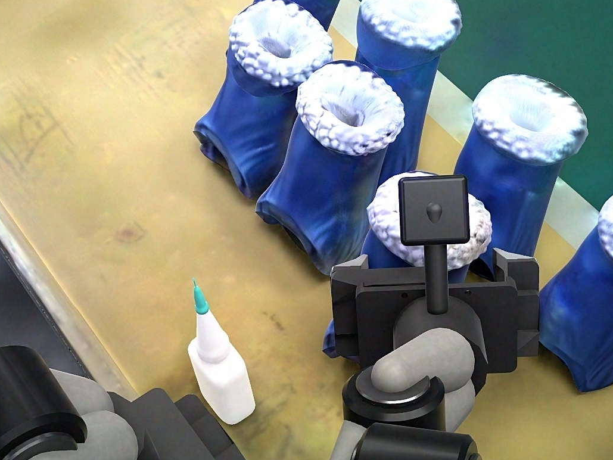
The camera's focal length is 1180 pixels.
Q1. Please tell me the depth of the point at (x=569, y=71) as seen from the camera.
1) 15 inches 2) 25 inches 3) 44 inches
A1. 3)

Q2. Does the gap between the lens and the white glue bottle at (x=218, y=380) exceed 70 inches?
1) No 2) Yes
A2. 1)

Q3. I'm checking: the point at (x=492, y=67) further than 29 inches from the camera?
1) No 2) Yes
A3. 2)

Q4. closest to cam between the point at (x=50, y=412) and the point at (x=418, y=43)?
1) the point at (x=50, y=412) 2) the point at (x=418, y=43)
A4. 1)

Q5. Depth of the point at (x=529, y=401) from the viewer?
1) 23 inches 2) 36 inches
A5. 2)

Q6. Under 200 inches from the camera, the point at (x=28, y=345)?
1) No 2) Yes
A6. 2)

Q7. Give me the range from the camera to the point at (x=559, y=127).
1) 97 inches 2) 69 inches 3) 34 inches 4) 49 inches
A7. 3)

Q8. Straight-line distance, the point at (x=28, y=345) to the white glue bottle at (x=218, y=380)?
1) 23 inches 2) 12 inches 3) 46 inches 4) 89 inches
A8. 3)

